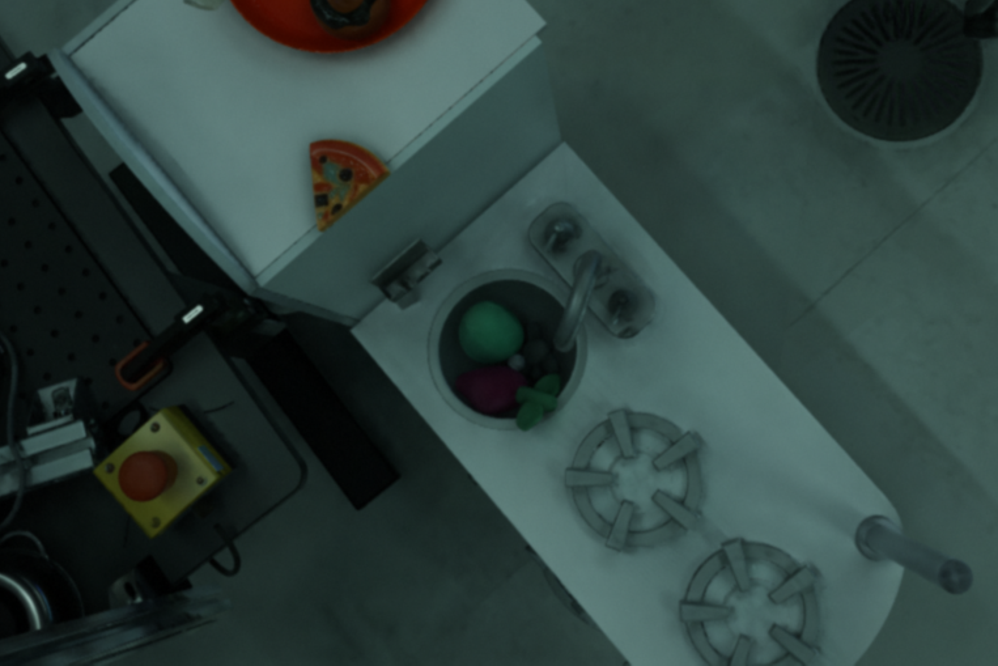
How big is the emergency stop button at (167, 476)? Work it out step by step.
Real size ≈ 8.9 cm
Opposite edges: (126, 512), (213, 438)
Apparent size = √((213 − 126)² + (512 − 438)²) = 114 px
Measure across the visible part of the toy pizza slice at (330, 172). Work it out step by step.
Real size ≈ 5.6 cm
Opposite edges: (310, 148), (357, 203)
Apparent size = √((357 − 310)² + (203 − 148)²) = 72 px
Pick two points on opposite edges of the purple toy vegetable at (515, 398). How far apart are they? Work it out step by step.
Real size ≈ 10.7 cm
Opposite edges: (457, 390), (557, 405)
Apparent size = √((557 − 457)² + (405 − 390)²) = 101 px
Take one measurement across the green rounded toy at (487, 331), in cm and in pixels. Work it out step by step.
Real size ≈ 6.6 cm
Opposite edges: (467, 310), (511, 355)
Apparent size = √((511 − 467)² + (355 − 310)²) = 63 px
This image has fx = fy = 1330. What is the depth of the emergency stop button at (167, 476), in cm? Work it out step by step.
Distance = focal length × real size ÷ apparent size = 1330 × 8.9 ÷ 114 = 103.8 cm
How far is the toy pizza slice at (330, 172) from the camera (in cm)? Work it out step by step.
Distance = focal length × real size ÷ apparent size = 1330 × 5.6 ÷ 72 = 103.4 cm
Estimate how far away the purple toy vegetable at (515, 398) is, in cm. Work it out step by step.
Distance = focal length × real size ÷ apparent size = 1330 × 10.7 ÷ 101 = 140.9 cm
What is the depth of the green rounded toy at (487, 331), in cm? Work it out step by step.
Distance = focal length × real size ÷ apparent size = 1330 × 6.6 ÷ 63 = 139.3 cm
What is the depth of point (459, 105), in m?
1.029
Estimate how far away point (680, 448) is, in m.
1.320
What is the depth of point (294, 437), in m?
1.815
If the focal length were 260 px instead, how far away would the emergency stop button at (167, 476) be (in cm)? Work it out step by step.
Distance = focal length × real size ÷ apparent size = 260 × 8.9 ÷ 114 = 20.3 cm
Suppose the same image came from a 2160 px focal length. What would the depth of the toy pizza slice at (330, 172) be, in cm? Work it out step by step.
Distance = focal length × real size ÷ apparent size = 2160 × 5.6 ÷ 72 = 168.0 cm
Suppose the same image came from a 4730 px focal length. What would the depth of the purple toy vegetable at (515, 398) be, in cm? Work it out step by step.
Distance = focal length × real size ÷ apparent size = 4730 × 10.7 ÷ 101 = 501.1 cm
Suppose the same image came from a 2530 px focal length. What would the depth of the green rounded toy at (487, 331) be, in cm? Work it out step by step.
Distance = focal length × real size ÷ apparent size = 2530 × 6.6 ÷ 63 = 265.0 cm
